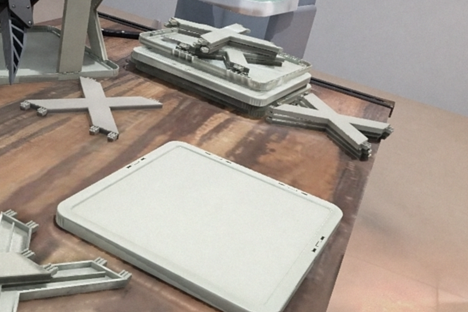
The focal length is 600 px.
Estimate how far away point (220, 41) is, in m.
1.057
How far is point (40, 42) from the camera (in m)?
1.099
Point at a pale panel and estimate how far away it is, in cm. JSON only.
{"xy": [167, 234], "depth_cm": 60.0}
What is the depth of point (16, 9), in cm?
61.7
